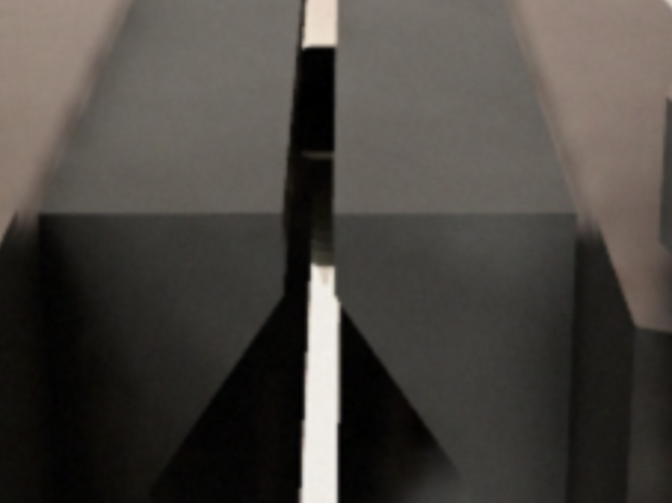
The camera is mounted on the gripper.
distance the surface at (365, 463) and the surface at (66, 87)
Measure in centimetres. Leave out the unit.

1.9

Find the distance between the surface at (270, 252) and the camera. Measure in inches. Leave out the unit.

2.4

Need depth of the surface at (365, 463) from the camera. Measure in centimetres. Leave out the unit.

7.7

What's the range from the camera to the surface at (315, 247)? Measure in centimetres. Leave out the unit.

12.9

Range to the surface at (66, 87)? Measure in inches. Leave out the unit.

2.8

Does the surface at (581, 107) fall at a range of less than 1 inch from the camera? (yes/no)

No

